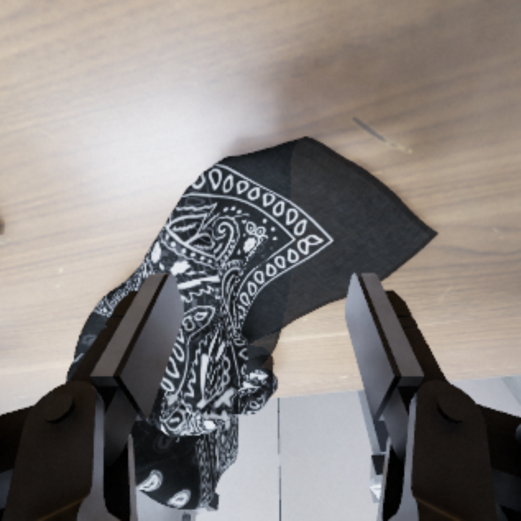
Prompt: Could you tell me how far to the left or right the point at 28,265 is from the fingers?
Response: Left 6.6 inches.

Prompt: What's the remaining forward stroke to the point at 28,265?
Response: 3.3 inches.

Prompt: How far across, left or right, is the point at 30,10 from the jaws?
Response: Left 3.7 inches.

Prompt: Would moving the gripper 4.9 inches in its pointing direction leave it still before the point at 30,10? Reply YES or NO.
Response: NO.

